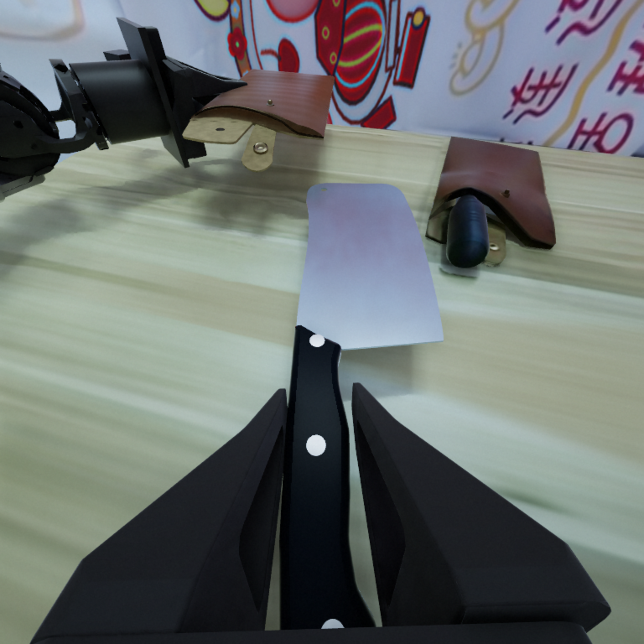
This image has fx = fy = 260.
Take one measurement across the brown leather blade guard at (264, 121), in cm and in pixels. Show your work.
True span ≈ 12.4 cm
Edges: (193, 115), (325, 127)
Span in the image = √((325 - 193)² + (127 - 115)²) = 133 px
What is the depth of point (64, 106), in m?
0.249
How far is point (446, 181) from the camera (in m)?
0.282
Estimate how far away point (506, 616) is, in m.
0.034
